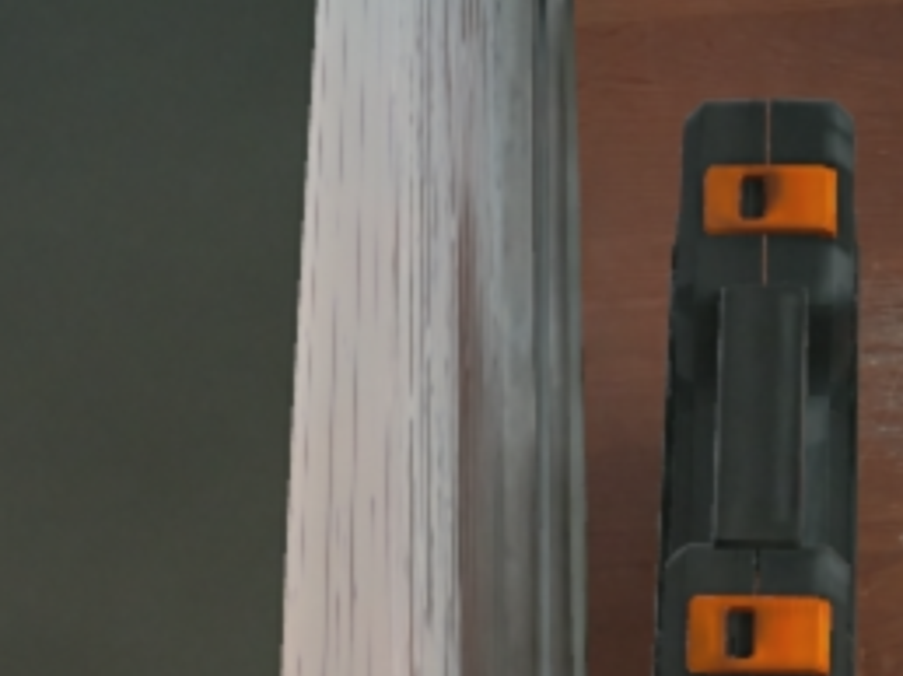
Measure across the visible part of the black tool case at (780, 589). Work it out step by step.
Physical size ≈ 8.1 cm
Edge pixels: (658, 586), (857, 591)
Size in pixels = √((857 - 658)² + (591 - 586)²) = 199 px
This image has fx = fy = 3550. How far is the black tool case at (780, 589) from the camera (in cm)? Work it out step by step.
Distance from the camera = focal length × physical size / size in pixels = 3550 × 8.1 / 199 = 144.5 cm
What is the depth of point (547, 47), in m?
1.987
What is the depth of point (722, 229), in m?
1.540
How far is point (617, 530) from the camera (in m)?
1.805
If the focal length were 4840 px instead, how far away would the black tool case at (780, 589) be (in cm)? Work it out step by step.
Distance from the camera = focal length × physical size / size in pixels = 4840 × 8.1 / 199 = 197.0 cm
